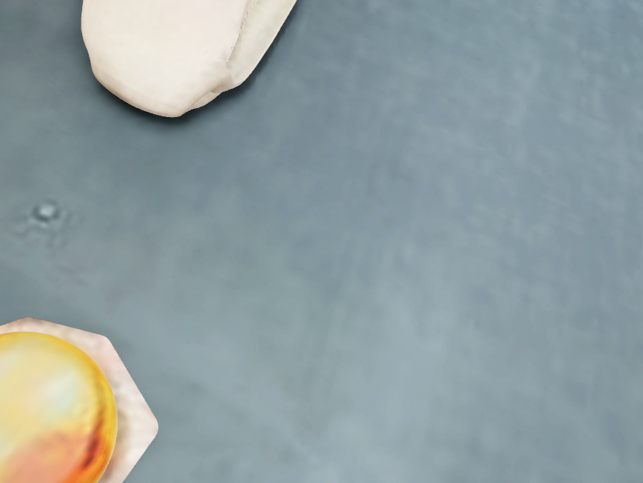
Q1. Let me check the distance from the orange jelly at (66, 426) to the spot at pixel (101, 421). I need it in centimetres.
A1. about 1.1 cm

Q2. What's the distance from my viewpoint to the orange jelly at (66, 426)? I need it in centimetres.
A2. about 24.8 cm

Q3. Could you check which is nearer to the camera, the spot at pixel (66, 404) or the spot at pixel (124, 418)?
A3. the spot at pixel (66, 404)

